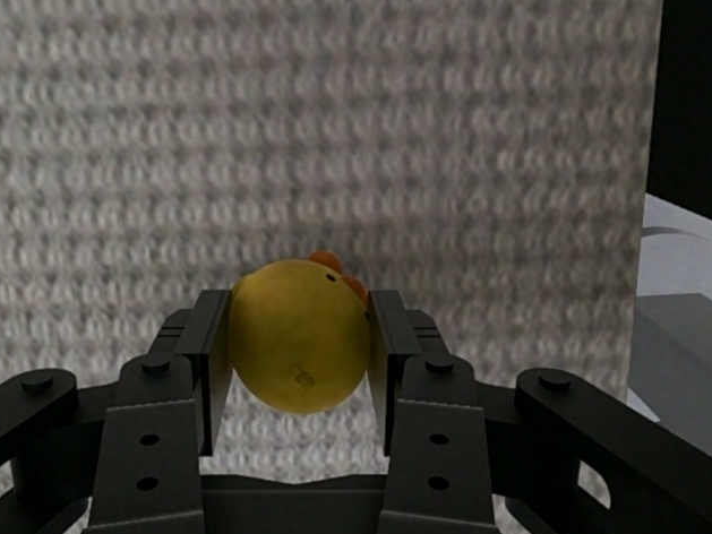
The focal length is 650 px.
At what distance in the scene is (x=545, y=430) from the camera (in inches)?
4.19

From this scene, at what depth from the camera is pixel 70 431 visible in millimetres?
104

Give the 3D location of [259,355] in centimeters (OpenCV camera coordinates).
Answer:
(-2.1, 1.9, 14.1)

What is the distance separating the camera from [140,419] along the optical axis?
88 millimetres

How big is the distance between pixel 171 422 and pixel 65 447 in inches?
1.14

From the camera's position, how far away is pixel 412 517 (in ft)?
0.227

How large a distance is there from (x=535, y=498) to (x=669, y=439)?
2.5 centimetres

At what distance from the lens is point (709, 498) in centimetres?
8.6

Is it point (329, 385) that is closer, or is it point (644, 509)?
point (644, 509)

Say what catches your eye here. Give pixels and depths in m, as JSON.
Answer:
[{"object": "small yellow toy chick", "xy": [306, 350], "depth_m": 0.141}]

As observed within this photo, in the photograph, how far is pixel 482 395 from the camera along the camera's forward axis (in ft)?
0.387

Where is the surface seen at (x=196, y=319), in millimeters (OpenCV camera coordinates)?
(-33, 11, 135)

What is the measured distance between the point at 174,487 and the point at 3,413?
1.55 inches

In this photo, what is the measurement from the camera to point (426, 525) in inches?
2.67

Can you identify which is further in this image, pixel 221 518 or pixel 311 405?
pixel 311 405

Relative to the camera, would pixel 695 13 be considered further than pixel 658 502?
Yes

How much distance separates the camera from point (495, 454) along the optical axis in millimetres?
112
